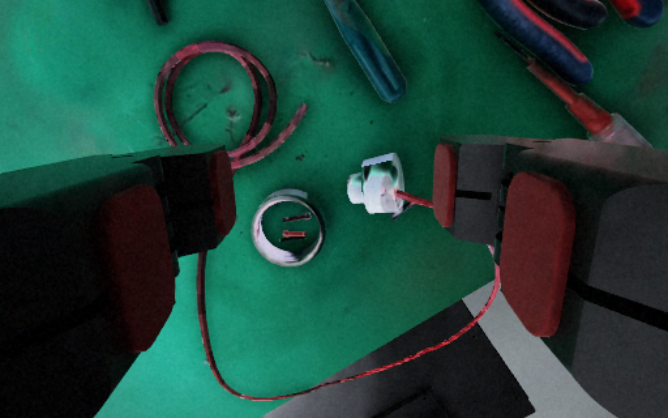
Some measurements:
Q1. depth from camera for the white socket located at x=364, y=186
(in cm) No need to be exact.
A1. Roughly 20 centimeters

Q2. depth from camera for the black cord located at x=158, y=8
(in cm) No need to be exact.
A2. Roughly 20 centimeters

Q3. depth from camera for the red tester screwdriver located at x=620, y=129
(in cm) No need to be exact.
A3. Roughly 21 centimeters

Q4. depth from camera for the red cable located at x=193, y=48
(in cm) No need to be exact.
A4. Roughly 20 centimeters

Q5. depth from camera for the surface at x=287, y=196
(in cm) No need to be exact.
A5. Roughly 22 centimeters

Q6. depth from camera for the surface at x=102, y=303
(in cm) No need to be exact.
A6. Roughly 6 centimeters

